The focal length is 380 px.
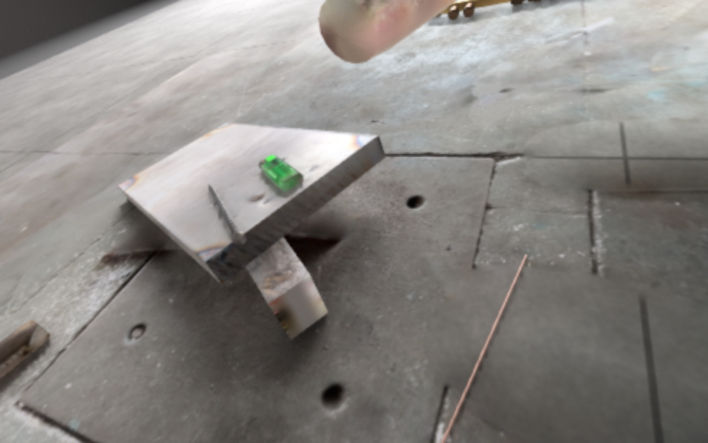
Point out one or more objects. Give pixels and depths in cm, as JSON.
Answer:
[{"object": "wooden mallet", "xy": [25, 340], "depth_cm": 36.4}, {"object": "small support block", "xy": [278, 262], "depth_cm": 31.3}, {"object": "green lighter", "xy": [289, 173], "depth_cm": 34.7}]

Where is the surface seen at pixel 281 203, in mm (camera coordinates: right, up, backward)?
(-64, 15, -329)

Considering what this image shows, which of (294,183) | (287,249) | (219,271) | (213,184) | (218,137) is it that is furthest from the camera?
(218,137)

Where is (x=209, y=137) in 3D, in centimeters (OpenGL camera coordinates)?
(-23.6, 13.6, -61.5)

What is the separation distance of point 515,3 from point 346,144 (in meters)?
0.687

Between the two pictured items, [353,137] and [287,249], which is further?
[353,137]

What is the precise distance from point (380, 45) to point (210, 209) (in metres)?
0.296

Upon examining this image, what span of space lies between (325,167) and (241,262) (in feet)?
0.385

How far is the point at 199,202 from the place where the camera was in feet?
1.307

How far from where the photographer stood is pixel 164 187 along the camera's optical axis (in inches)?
18.89

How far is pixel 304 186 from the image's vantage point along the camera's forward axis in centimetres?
34.1

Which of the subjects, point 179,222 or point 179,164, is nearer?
point 179,222

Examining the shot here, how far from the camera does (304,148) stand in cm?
41.9

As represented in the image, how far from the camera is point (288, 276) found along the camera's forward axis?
11.78 inches

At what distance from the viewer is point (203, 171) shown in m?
0.477

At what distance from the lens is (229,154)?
49.9cm

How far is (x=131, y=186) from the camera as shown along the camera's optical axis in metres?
0.539

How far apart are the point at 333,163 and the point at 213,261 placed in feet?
0.460
